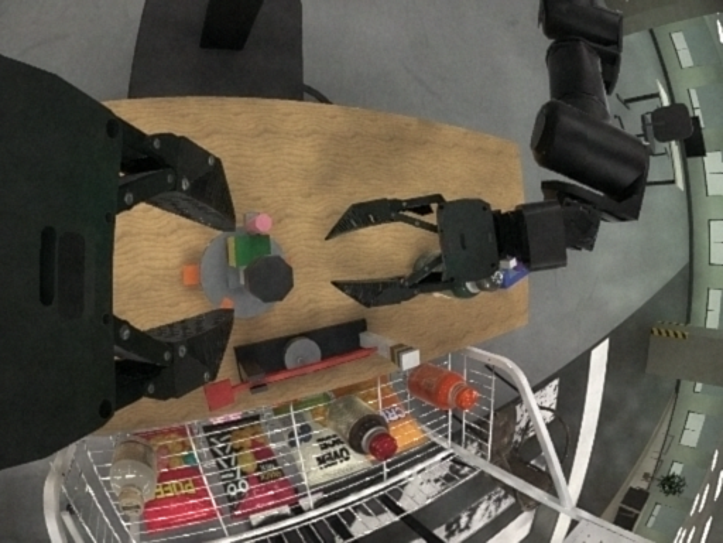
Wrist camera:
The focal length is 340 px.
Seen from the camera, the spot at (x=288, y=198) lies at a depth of 39.8 cm.
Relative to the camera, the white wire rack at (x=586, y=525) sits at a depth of 35.9 cm.
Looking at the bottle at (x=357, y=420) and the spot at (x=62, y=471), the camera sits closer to the spot at (x=62, y=471).
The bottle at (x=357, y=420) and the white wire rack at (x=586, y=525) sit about 43.0 cm from each other.
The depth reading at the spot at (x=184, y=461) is 53.9 cm.
